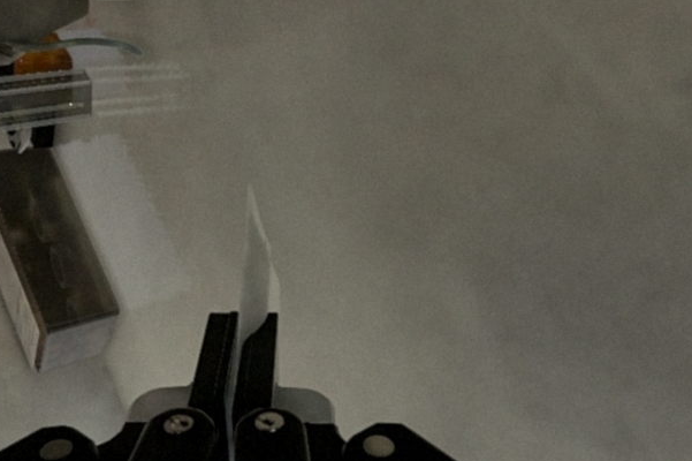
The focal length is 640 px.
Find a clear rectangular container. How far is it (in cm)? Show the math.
Location: (33, 101)
Endpoints: (31, 73), (38, 125)
Apparent size = √((38 - 31)² + (125 - 73)²) = 52 px
Physical size ≈ 3.9 cm
Depth = focal length · physical size / apparent size = 640 · 3.9 / 52 = 48.0 cm
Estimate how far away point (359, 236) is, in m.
0.289
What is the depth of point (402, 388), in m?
0.292
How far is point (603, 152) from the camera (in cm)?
18.7
